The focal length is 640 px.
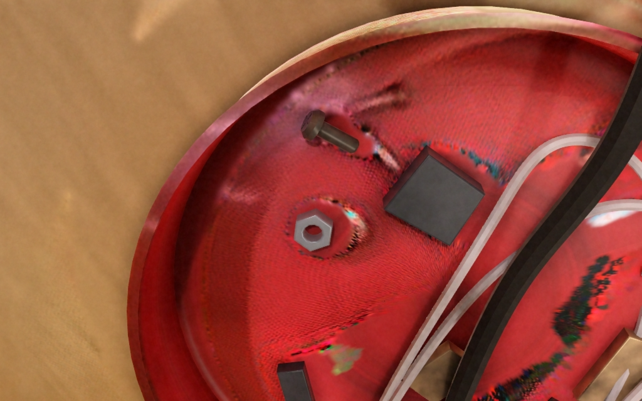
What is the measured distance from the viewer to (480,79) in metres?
0.103

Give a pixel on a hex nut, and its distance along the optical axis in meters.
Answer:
(326, 225), 0.113 meters

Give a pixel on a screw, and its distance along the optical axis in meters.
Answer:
(311, 130), 0.104 meters

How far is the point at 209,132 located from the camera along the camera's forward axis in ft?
0.302

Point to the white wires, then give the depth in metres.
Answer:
(499, 210), 0.110 metres

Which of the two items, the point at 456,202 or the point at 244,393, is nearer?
the point at 456,202

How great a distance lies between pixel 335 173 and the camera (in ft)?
0.366

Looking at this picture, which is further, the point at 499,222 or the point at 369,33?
the point at 499,222

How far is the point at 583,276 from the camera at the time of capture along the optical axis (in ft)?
0.384

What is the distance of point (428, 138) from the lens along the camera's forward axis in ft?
0.354

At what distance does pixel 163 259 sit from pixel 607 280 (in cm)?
8.1

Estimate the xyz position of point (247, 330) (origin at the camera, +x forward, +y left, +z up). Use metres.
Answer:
(0.127, 0.015, -0.026)

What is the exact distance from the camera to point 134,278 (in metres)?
0.103

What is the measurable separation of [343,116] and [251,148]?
0.017m

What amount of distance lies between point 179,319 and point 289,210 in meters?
0.033

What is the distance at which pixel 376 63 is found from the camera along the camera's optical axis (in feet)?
0.339

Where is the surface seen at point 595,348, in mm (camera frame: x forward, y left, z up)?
(124, -53, -29)

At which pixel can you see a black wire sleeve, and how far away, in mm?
(479, 352), 115 mm

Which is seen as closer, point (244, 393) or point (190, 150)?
point (190, 150)

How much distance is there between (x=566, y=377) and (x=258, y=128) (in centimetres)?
7.8

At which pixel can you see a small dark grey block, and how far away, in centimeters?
(287, 374), 12.8 centimeters

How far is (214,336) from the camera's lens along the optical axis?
128 mm
